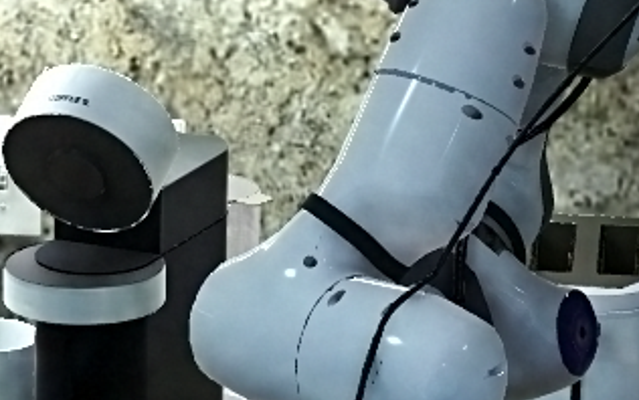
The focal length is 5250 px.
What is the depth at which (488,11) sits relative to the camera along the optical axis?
3.73m

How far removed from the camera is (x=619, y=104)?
480.3 centimetres

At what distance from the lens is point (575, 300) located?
4169mm

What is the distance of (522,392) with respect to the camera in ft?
13.74

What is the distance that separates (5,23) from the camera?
4804mm

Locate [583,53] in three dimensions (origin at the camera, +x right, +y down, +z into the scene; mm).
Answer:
(192, -107, 3821)

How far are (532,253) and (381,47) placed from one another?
10.19 inches

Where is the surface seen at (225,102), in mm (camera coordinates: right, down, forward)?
(-86, -90, 4817)

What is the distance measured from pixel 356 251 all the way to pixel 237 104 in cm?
109.6

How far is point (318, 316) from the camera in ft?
12.10

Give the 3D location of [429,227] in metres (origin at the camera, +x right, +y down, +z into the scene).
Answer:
(0.078, 0.019, 3.718)

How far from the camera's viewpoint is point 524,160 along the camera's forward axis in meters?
4.19

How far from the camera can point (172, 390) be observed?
4560 millimetres

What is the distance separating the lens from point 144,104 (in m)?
4.42
